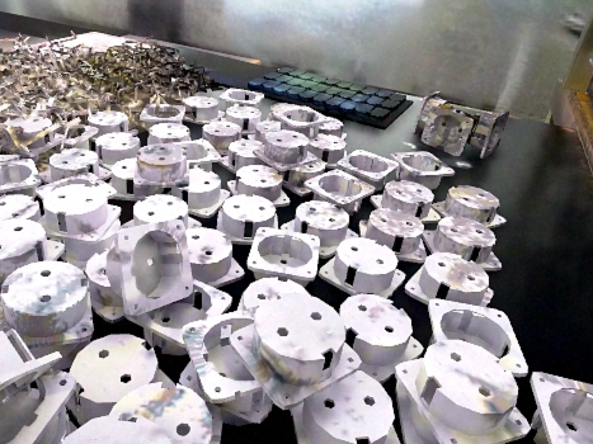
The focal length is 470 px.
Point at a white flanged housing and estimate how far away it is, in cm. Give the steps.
Pixel: (75, 315)
Opposite edges: (38, 262), (47, 346)
Span in pixels = sqrt((47 - 38)^2 + (346 - 262)^2) = 84 px
Actual span: about 4.6 cm
Distance from the camera = focal length * actual span / span in pixels = 470 * 4.6 / 84 = 25.7 cm
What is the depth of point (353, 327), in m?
0.258
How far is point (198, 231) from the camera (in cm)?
32.7
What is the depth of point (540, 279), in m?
0.338
